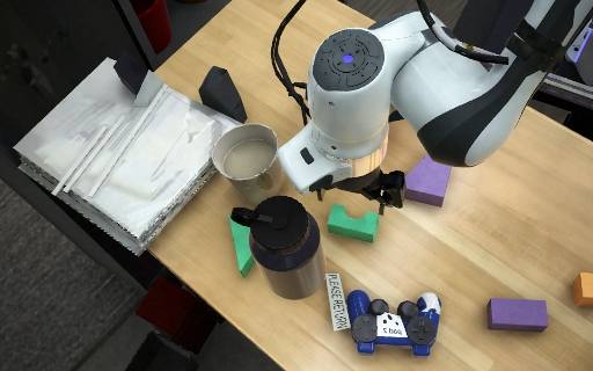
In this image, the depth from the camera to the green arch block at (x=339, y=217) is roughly 952 mm.
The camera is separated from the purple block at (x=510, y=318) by 854 mm.
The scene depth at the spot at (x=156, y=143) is 1019 mm.
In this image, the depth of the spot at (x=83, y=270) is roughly 2116 mm.
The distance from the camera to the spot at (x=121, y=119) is 1045 mm.
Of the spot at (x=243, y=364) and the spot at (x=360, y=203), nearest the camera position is the spot at (x=360, y=203).
